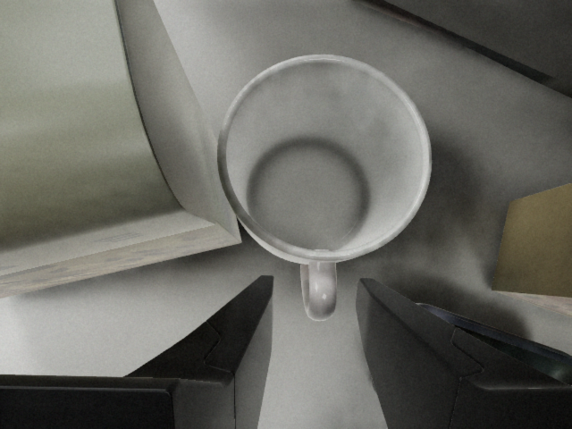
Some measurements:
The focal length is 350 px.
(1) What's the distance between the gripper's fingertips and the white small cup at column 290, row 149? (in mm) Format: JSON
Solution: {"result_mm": 71}
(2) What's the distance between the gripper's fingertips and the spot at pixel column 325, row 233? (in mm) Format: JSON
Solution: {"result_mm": 45}
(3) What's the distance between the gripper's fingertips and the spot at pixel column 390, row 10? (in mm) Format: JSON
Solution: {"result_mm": 139}
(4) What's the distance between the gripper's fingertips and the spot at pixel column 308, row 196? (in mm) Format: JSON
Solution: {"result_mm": 54}
